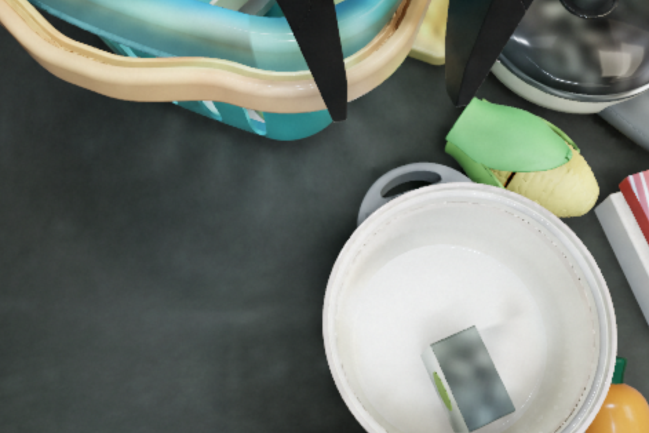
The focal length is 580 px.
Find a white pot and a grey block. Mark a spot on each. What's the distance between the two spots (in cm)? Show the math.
White pot: at (551, 305), depth ≈ 28.1 cm
Grey block: at (465, 388), depth ≈ 23.7 cm
Offset in the image plane ≈ 5.5 cm
Depth offset = 28.1 - 23.7 = 4.4 cm
Distance = √(offset in the image plane² + depth offset²) = √(5.5² + 4.4²) = 7.0 cm
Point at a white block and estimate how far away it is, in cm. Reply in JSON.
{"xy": [611, 219], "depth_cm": 29.7}
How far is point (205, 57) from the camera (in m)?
0.201
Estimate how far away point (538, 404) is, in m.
0.269
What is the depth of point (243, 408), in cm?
26.7
